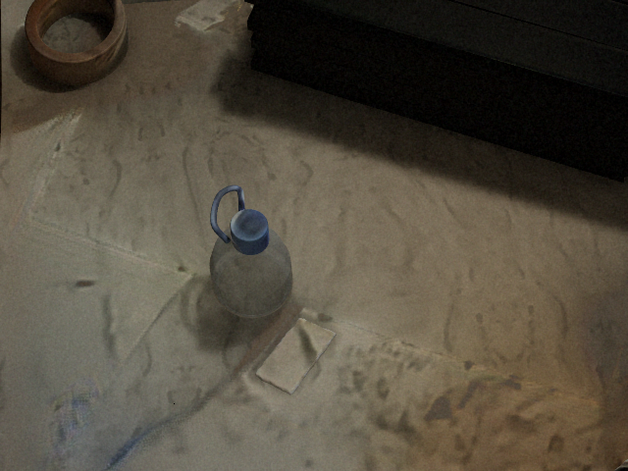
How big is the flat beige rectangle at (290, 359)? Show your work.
Actual span ≈ 7.4 cm
Edge pixels: (272, 385), (317, 325)
Span in the image = √((317 − 272)² + (385 − 325)²) = 75 px
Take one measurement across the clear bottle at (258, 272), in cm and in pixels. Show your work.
Actual span ≈ 7.7 cm
Edge pixels: (209, 272), (292, 272)
Span in the image = 292 − 209 = 83 px
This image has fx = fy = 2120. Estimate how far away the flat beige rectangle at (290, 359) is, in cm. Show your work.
Distance from the camera = focal length × actual span / span in the image = 2120 × 7.4 / 75 = 209.2 cm
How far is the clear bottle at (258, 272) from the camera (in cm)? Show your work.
Distance from the camera = focal length × actual span / span in the image = 2120 × 7.7 / 83 = 196.7 cm
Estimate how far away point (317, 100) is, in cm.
212.3
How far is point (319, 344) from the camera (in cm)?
199.2
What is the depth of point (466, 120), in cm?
207.4
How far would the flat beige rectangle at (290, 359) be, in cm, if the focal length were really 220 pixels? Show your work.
Distance from the camera = focal length × actual span / span in the image = 220 × 7.4 / 75 = 21.7 cm
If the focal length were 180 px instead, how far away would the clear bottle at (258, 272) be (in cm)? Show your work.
Distance from the camera = focal length × actual span / span in the image = 180 × 7.7 / 83 = 16.7 cm
